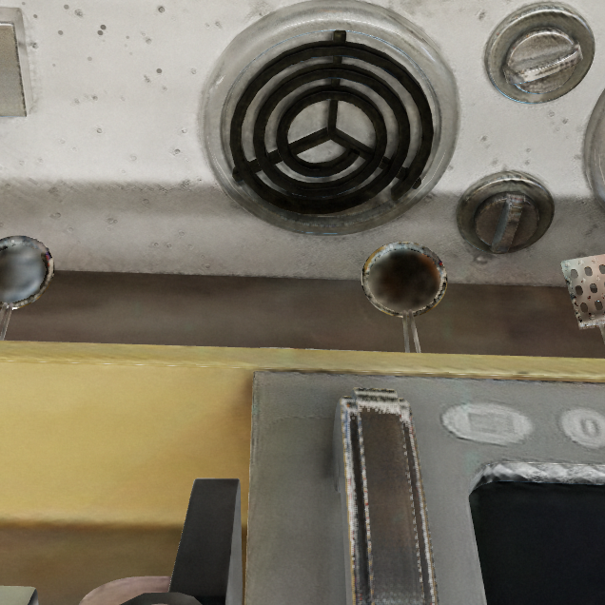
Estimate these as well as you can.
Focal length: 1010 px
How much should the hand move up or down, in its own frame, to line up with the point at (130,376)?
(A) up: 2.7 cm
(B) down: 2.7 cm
(B)

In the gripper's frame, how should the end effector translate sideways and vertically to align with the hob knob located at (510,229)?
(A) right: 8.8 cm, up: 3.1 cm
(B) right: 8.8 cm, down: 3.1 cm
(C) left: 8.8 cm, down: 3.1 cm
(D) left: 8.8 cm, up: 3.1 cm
(B)

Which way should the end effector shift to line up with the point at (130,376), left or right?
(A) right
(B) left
(B)

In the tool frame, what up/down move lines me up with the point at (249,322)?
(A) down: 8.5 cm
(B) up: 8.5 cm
(A)

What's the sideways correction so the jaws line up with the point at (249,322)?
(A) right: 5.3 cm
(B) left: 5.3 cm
(B)

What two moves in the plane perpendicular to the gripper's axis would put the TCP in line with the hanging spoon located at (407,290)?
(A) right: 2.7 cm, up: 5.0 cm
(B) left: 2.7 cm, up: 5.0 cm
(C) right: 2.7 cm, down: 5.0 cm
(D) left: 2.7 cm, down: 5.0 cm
(C)

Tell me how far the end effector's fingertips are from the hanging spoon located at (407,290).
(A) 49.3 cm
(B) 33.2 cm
(B)

